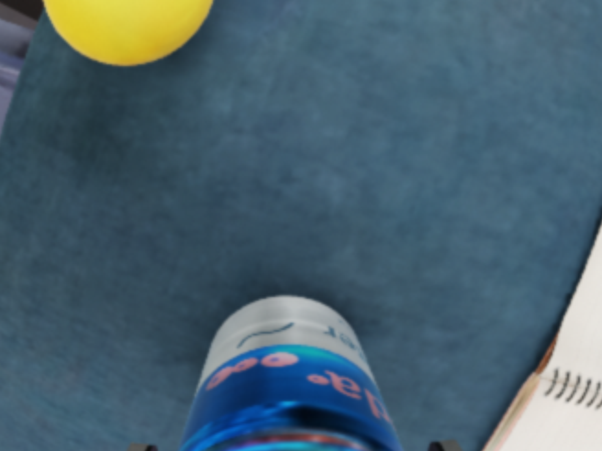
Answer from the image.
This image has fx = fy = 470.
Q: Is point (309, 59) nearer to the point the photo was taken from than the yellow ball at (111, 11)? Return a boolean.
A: False
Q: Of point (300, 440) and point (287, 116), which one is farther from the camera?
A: Point (287, 116).
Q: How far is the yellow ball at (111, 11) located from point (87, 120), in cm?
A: About 7.0 centimetres, straight-line.
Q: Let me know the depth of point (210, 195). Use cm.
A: Point (210, 195) sits about 18.8 centimetres away.
